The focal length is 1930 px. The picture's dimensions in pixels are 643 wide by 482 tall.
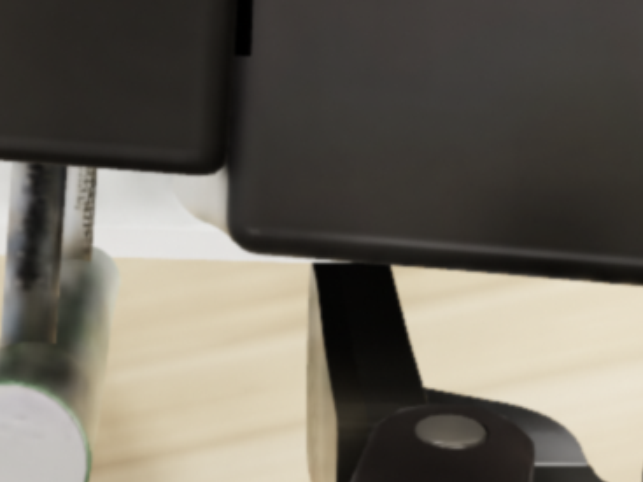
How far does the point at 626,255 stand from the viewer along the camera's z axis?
0.465ft

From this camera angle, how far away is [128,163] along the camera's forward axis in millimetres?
138

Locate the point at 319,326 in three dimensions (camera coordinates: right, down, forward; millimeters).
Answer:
(0, 7, 169)

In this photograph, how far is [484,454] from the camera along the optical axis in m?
0.137

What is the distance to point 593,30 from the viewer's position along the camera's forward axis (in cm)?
14.1

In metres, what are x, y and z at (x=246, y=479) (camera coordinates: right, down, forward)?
(-0.027, 0.087, 0.702)

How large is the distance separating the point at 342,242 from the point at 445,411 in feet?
0.049

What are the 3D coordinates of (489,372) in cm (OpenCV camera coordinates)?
(6.1, 4.8, 71.0)

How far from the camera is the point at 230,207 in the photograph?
140 mm

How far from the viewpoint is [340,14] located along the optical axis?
0.457 ft

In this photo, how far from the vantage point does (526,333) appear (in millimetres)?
711

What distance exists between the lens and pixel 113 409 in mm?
697

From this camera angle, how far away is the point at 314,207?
0.139 m
